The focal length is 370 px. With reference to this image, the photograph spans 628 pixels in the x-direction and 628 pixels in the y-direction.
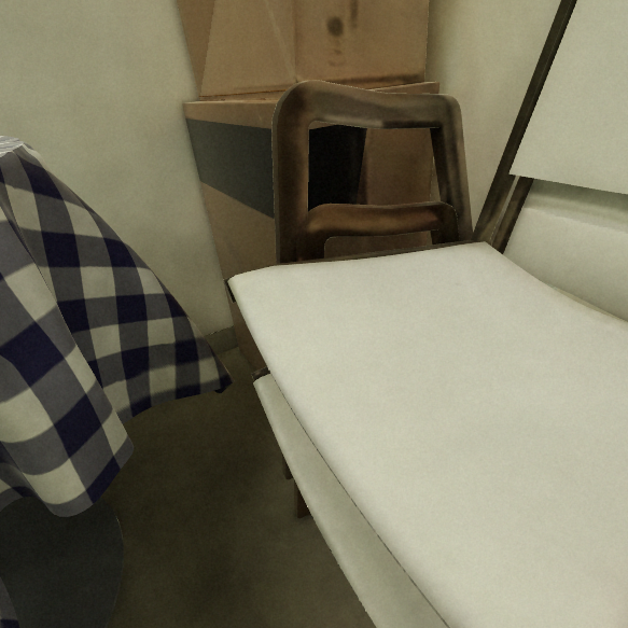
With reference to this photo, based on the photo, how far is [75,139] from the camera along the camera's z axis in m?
0.89

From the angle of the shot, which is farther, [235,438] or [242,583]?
[235,438]

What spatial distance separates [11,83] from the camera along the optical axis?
31.68 inches

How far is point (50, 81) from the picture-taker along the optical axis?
830mm

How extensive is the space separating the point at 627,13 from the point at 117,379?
79.3 centimetres

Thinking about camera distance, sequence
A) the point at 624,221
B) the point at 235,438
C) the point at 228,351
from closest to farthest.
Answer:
the point at 624,221, the point at 235,438, the point at 228,351

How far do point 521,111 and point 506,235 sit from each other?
179mm

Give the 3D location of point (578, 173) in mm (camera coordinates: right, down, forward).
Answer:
(349, -183, 484)

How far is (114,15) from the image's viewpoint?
0.83 metres

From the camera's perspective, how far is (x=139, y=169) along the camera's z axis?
0.98 m

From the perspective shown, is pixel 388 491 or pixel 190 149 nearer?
pixel 388 491

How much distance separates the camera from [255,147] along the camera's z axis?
65.5cm

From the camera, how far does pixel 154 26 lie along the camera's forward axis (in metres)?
0.87

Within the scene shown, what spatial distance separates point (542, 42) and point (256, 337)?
25.32 inches

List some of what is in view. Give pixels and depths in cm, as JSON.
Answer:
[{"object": "chair", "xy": [470, 459], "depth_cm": 23.0}]

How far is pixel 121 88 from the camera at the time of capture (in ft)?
2.92

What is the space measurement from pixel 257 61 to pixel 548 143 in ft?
1.58

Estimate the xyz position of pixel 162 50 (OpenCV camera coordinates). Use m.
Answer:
(-0.353, -0.614, 0.896)
